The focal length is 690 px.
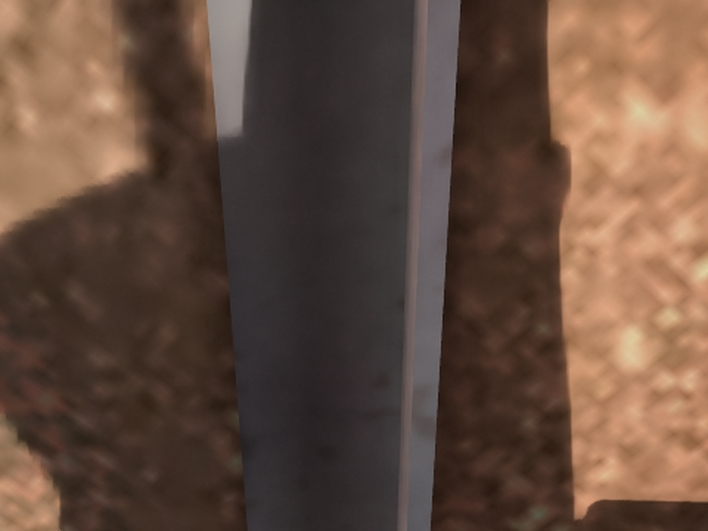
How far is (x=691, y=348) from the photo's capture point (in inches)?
3.50

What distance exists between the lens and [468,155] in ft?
0.26

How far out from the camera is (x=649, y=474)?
0.317 ft

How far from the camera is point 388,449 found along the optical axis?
93mm

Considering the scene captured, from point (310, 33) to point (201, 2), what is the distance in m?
0.01

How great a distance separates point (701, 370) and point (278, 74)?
0.07 m

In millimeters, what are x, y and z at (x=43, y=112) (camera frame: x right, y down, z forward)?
(-36, -18, 80)

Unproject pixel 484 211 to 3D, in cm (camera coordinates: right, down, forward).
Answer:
(1.5, -0.6, 8.3)

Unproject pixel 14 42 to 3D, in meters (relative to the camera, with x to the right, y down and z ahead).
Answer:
(-0.038, -0.025, 0.077)

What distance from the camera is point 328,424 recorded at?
0.09m

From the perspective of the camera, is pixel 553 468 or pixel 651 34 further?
pixel 553 468

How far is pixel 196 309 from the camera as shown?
0.292 feet

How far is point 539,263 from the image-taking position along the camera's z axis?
0.09 meters

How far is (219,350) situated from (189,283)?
1.0 centimetres

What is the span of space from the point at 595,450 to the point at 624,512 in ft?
0.04

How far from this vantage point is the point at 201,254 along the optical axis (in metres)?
0.09

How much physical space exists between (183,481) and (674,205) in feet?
0.25

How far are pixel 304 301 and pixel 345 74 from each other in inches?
1.08

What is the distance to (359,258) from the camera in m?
0.08

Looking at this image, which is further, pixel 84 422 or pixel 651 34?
pixel 84 422
